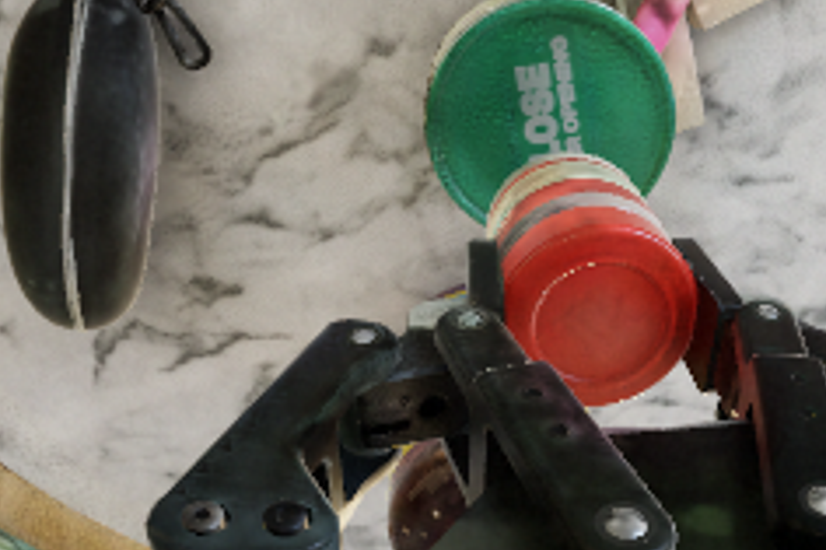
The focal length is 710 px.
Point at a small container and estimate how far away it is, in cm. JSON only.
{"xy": [600, 187], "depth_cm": 16.0}
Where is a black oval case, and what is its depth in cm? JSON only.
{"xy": [85, 155], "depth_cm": 23.3}
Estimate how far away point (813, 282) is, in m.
0.334
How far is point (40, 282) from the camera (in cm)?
24.9
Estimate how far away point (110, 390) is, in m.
0.349
